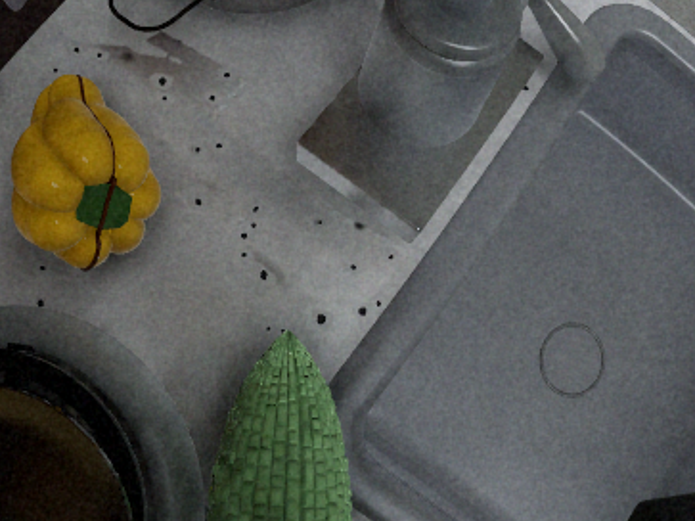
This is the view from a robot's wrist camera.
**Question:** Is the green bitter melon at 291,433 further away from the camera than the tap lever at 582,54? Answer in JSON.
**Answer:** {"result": false}

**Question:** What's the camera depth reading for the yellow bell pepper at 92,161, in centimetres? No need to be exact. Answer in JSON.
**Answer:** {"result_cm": 16}

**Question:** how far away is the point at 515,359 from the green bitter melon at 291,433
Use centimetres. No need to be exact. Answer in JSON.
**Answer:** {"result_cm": 14}

